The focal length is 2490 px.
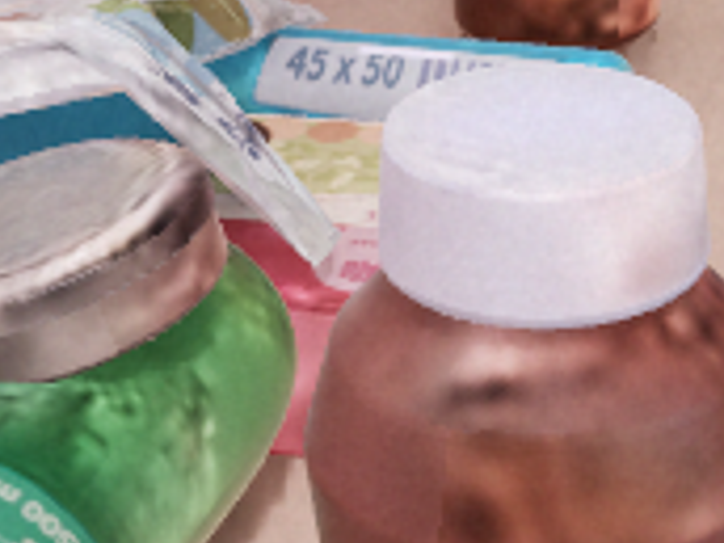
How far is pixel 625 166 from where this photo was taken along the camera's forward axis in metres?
0.293

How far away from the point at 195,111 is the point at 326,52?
10.4 cm

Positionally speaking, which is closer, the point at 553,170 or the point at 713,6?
the point at 553,170

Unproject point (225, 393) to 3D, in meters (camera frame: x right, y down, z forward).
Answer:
(-0.025, 0.023, 0.462)

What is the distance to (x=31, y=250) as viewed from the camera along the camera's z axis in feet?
1.445

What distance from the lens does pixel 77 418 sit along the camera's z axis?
0.429m

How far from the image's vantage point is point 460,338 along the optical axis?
30.1 centimetres

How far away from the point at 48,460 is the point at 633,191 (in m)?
0.155

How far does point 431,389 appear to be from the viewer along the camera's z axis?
30.0cm

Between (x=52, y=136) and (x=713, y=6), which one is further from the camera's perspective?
(x=713, y=6)

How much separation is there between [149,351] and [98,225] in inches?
1.02

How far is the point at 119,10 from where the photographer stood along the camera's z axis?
55.2 centimetres

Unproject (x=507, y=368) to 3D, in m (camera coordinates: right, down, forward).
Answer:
(0.017, 0.012, 0.298)

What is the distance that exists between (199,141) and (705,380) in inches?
8.68

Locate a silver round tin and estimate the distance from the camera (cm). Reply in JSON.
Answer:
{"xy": [44, 359], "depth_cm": 43.3}

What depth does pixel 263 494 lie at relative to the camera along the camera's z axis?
51.0cm

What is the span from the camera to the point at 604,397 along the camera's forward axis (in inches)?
11.65
